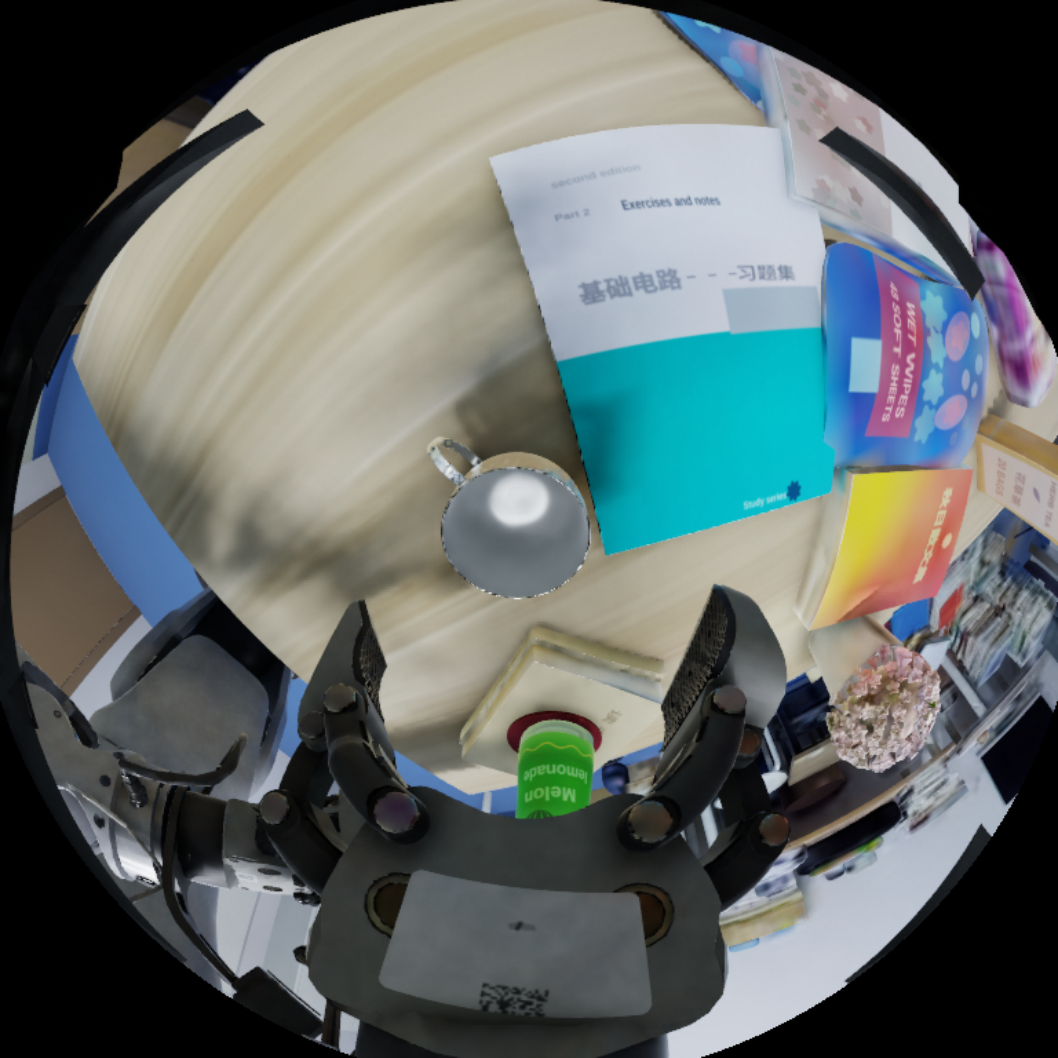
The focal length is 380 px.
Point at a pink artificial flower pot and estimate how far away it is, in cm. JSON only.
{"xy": [879, 695], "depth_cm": 20.4}
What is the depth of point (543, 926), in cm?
3.8
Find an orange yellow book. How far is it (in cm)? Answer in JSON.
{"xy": [882, 532], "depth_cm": 22.5}
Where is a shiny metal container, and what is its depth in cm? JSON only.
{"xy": [532, 551], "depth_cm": 25.3}
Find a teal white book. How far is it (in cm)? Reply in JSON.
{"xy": [652, 294], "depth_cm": 17.5}
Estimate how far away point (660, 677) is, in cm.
31.2
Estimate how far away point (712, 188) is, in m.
0.138
